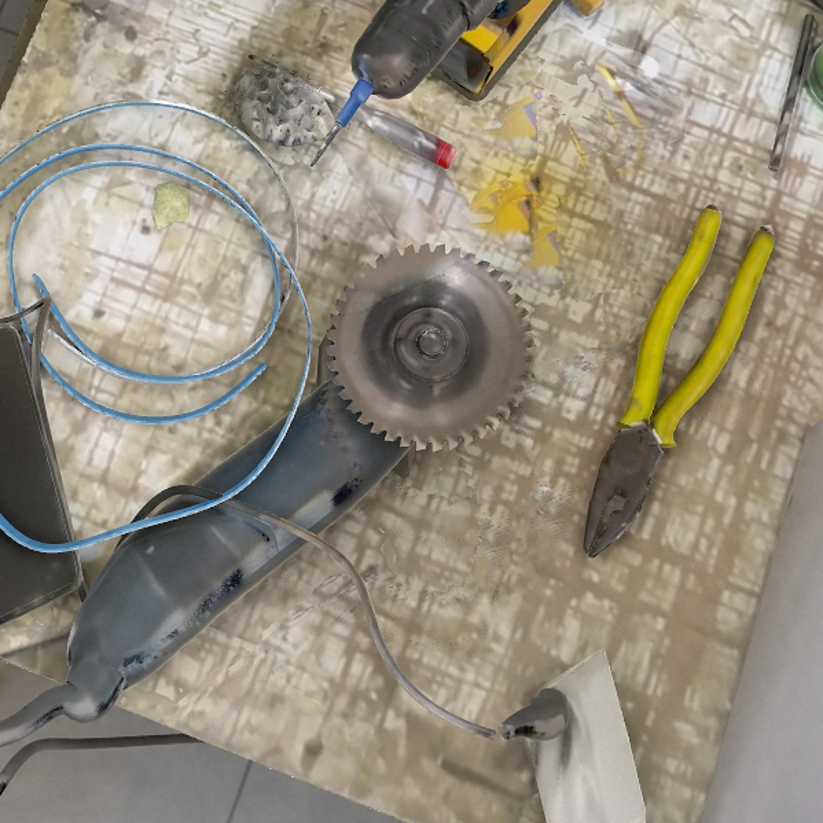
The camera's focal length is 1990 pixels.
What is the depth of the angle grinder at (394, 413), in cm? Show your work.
True size: about 15.5 cm
Opposite edges: (340, 517), (474, 264)
Size in pixels = sqrt((474 - 340)^2 + (517 - 264)^2) = 286 px
Distance from the camera = focal length * true size / size in pixels = 1990 * 15.5 / 286 = 107.8 cm
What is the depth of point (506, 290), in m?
1.058
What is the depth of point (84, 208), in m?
1.158
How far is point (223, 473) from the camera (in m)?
1.065
